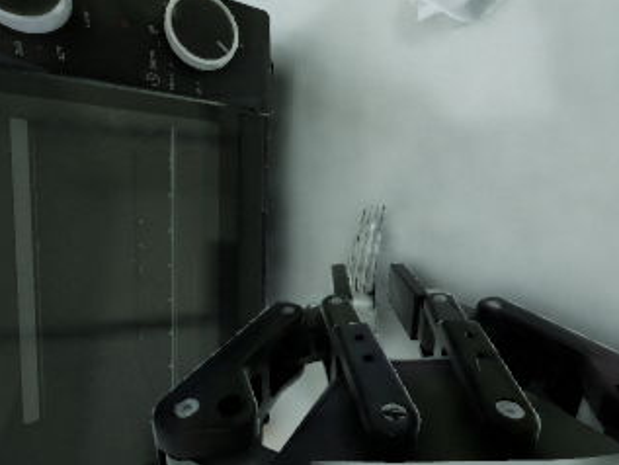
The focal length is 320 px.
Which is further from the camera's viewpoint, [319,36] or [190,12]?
[319,36]

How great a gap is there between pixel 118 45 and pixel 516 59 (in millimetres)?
216

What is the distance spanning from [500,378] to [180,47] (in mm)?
225

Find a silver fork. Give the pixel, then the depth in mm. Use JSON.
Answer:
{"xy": [360, 303], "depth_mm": 174}

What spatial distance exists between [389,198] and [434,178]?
0.095 feet

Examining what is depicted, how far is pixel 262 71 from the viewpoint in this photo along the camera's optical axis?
0.797ft

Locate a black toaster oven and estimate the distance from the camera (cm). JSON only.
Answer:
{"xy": [77, 251], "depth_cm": 20.1}

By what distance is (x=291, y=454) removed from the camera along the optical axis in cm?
6.7

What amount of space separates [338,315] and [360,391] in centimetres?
3.8

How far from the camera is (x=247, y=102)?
242 millimetres

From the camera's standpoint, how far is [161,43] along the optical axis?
21.0 centimetres

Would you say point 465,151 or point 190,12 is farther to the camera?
point 190,12

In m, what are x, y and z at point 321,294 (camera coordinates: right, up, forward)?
(0.006, -0.026, 0.139)

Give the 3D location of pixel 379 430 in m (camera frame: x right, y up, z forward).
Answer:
(0.015, -0.039, 0.064)

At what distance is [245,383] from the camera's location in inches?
3.25

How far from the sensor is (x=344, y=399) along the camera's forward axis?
7.9 cm

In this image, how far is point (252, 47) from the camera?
0.777 feet

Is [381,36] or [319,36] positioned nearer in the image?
[381,36]

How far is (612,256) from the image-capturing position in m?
0.098
